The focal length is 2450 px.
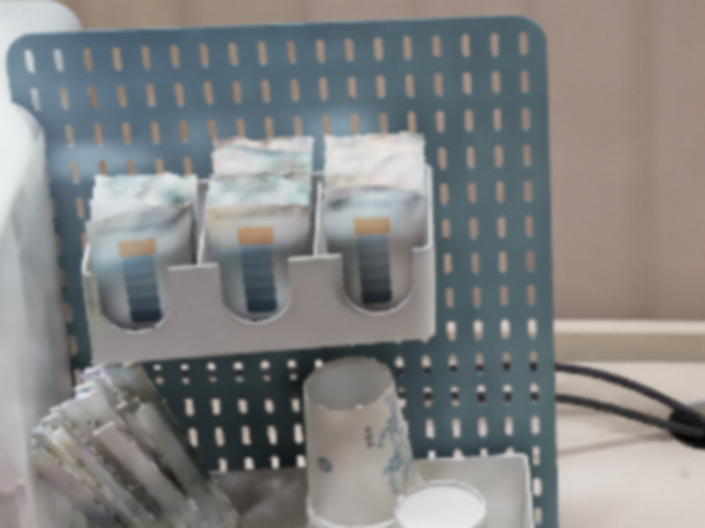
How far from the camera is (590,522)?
63.50 inches

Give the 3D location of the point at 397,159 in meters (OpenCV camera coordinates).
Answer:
(0.025, -0.057, 1.347)

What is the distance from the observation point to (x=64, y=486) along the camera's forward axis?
1422 millimetres

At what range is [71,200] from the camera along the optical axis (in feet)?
4.72

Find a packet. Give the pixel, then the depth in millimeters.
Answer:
(134, 284), 1329 millimeters

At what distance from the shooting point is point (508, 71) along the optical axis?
138.7 cm

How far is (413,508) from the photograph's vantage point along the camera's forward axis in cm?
142.1

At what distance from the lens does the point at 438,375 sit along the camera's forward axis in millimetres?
1494

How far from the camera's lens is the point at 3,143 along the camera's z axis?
137.3 centimetres

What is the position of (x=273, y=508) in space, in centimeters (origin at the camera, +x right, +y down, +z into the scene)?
(-4.9, 15.2, 152.6)

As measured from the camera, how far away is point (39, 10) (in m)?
1.50
